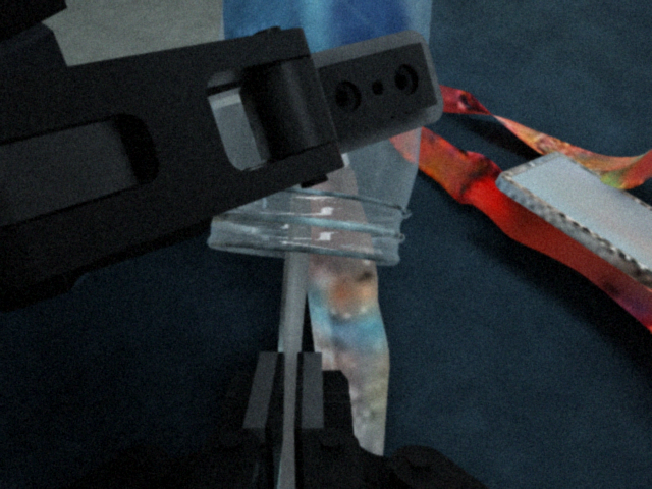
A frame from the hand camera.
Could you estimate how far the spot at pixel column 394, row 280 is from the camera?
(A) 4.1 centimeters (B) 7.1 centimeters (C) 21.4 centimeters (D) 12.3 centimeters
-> (C) 21.4 centimeters
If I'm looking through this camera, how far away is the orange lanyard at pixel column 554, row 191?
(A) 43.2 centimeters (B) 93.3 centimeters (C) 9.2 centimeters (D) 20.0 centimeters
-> (D) 20.0 centimeters
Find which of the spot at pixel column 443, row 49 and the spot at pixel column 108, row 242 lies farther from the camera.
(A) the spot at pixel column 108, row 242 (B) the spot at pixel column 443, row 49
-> (B) the spot at pixel column 443, row 49
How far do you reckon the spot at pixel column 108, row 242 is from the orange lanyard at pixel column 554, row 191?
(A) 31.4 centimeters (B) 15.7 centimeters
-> (B) 15.7 centimeters
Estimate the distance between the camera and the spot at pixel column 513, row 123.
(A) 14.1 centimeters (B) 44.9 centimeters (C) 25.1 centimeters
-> (C) 25.1 centimeters
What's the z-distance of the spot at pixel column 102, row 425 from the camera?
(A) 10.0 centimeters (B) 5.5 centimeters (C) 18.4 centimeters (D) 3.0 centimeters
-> (C) 18.4 centimeters
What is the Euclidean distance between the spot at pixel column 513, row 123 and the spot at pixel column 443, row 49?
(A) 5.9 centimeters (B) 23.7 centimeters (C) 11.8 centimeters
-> (A) 5.9 centimeters
